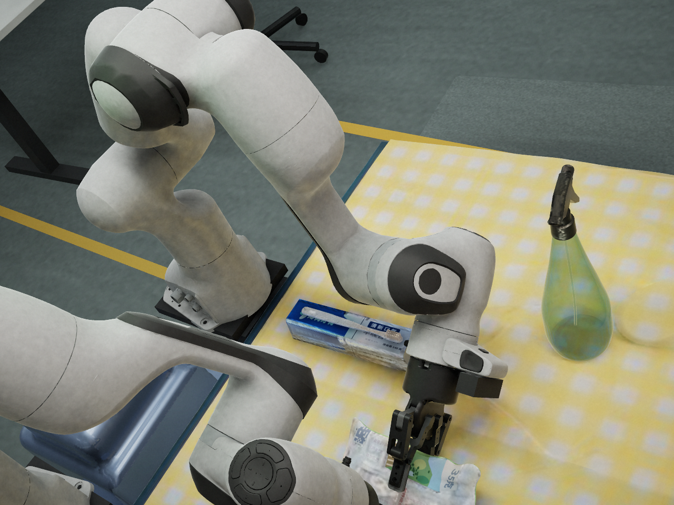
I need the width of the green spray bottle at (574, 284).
Just about 88 mm.
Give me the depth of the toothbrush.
Roughly 1269 mm.
